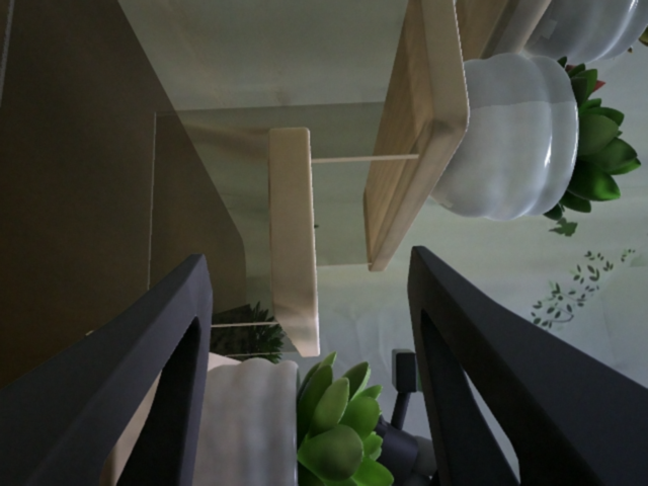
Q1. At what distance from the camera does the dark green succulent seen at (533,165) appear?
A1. approx. 6.5 in

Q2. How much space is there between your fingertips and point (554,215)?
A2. approx. 4.7 in

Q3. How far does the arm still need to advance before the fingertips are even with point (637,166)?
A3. approx. 2.3 in

